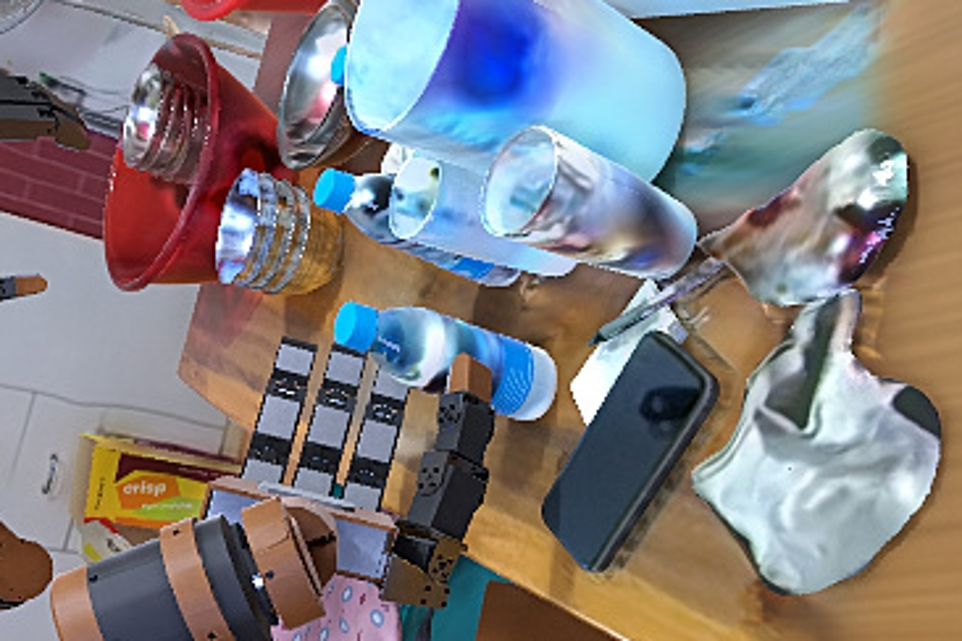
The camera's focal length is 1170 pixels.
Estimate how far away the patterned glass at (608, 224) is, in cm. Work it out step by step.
True size ≈ 14.6 cm
Endpoints: (489, 165), (683, 262)
Size in pixels = √((683 - 489)² + (262 - 165)²) = 217 px
Distance from the camera = focal length · true size / size in pixels = 1170 · 14.6 / 217 = 78.7 cm
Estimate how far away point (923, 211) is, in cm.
66.7
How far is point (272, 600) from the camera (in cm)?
53.0
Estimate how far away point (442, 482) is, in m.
0.757
